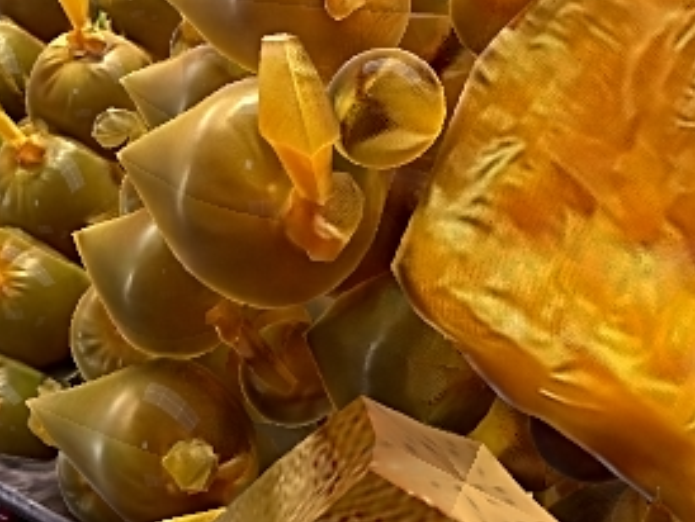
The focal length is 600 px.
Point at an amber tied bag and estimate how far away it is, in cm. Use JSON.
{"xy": [262, 201], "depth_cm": 26.8}
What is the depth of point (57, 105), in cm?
47.4
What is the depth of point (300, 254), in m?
0.282
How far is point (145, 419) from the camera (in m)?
0.337
